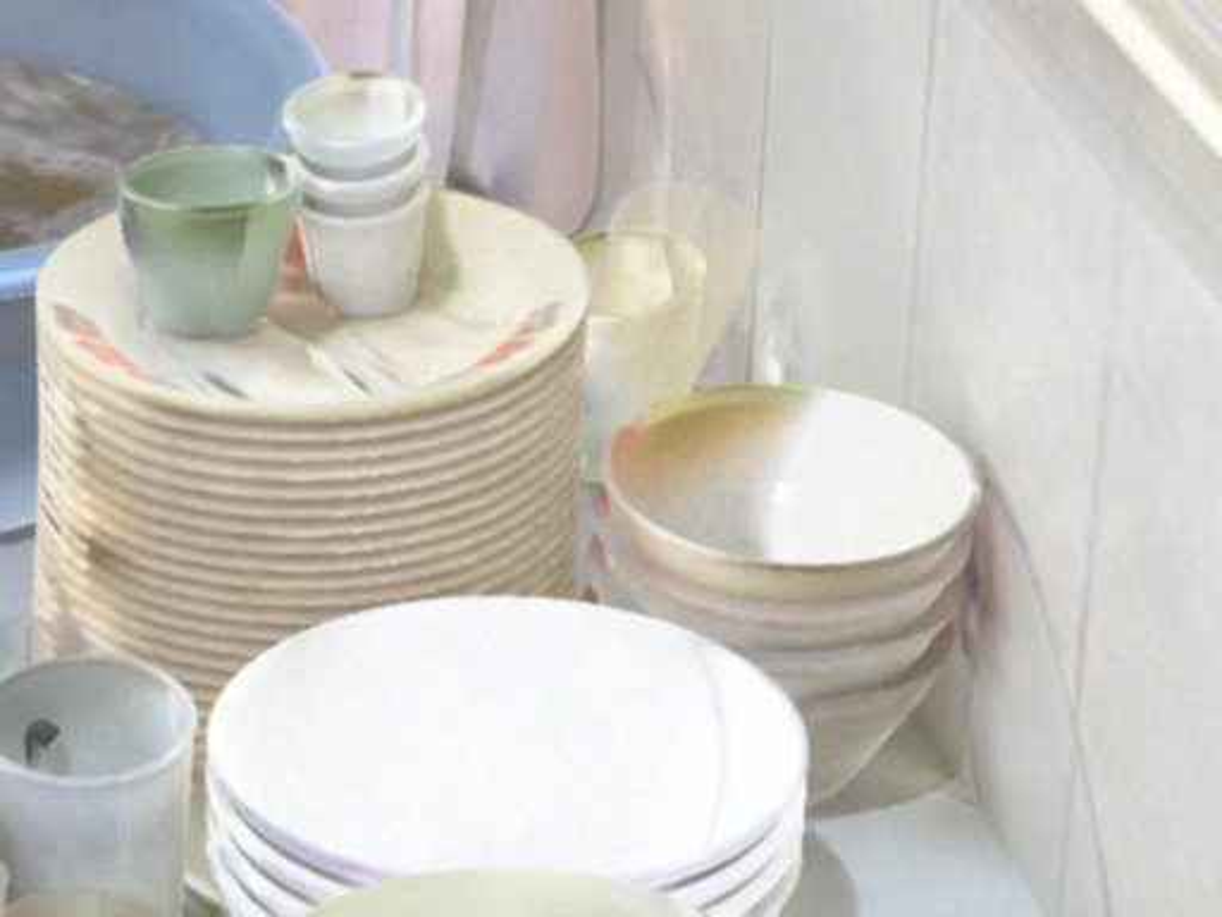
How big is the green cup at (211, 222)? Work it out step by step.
Physical size ≈ 7.3 cm
Edge pixels: (211, 146), (211, 338)
Size in pixels = 338 - 146 = 192 px
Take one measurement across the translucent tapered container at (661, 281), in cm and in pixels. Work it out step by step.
Physical size ≈ 8.3 cm
Edge pixels: (616, 362), (714, 191)
Size in pixels = sqrt((714 - 616)^2 + (362 - 191)^2) = 197 px
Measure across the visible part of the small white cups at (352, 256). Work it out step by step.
Physical size ≈ 4.4 cm
Edge pixels: (308, 269), (422, 238)
Size in pixels = sqrt((422 - 308)^2 + (269 - 238)^2) = 118 px
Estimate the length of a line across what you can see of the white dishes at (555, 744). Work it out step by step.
Physical size ≈ 20.3 cm
Edge pixels: (208, 742), (808, 746)
Size in pixels = sqrt((808 - 208)^2 + (746 - 742)^2) = 600 px
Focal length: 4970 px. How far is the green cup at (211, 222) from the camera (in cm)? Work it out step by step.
Distance = focal length * physical size / size in pixels = 4970 * 7.3 / 192 = 189.0 cm
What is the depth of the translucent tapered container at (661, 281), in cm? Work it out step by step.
Distance = focal length * physical size / size in pixels = 4970 * 8.3 / 197 = 209.4 cm
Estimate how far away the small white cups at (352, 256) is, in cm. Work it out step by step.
Distance = focal length * physical size / size in pixels = 4970 * 4.4 / 118 = 185.3 cm
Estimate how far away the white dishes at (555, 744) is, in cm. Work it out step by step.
Distance = focal length * physical size / size in pixels = 4970 * 20.3 / 600 = 168.2 cm
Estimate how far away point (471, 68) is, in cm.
222.0
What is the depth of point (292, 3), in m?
2.248
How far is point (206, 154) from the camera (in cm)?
183.0
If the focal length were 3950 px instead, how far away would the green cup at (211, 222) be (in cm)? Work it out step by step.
Distance = focal length * physical size / size in pixels = 3950 * 7.3 / 192 = 150.2 cm
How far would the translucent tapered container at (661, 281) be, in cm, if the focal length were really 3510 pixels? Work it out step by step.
Distance = focal length * physical size / size in pixels = 3510 * 8.3 / 197 = 147.9 cm
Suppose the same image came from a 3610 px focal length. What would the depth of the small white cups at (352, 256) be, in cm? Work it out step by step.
Distance = focal length * physical size / size in pixels = 3610 * 4.4 / 118 = 134.6 cm
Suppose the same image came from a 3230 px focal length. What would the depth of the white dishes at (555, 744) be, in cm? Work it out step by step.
Distance = focal length * physical size / size in pixels = 3230 * 20.3 / 600 = 109.3 cm
